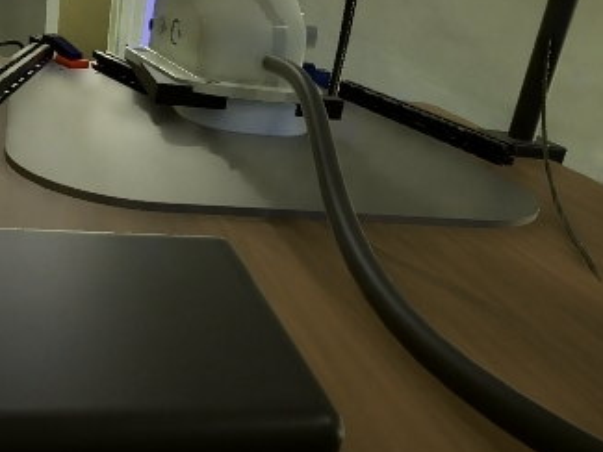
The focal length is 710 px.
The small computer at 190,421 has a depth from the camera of 16.6 cm.
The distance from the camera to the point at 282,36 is 62.1 cm.
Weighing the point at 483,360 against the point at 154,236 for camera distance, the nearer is the point at 154,236.
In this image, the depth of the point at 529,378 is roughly 32.6 cm.
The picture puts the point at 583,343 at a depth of 37.1 cm.
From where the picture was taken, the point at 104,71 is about 75.2 cm away.
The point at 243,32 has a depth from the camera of 60.6 cm.
